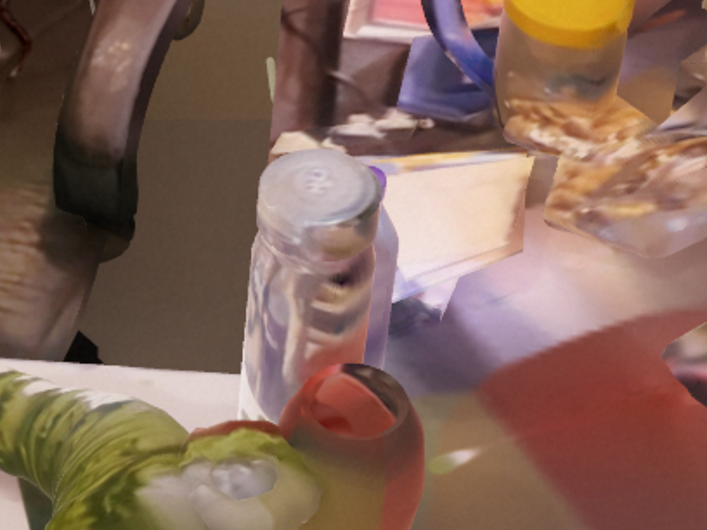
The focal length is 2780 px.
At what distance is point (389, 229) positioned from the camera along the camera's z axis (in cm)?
200.6

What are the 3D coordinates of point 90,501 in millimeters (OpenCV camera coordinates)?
(-171, 154, 1805)

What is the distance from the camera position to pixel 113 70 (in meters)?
2.372

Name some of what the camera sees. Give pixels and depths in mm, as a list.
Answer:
- rounded red container (330, 428): 1930 mm

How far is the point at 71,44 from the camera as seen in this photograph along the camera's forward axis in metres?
2.649

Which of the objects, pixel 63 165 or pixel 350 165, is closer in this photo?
pixel 350 165

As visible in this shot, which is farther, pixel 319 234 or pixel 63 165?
pixel 63 165

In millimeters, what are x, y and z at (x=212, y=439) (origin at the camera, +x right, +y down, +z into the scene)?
(-95, 117, 1861)

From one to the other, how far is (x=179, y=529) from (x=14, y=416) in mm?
186

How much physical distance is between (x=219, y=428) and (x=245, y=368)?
0.096 metres

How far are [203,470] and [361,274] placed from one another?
0.562ft

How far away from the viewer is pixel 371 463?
72.52 inches

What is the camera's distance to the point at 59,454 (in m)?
1.889

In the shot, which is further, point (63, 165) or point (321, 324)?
point (63, 165)

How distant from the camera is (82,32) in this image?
2.665 metres

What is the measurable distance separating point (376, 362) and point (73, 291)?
1.517ft

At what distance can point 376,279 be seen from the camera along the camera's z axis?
201.5 centimetres

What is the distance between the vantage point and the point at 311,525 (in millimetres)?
1872
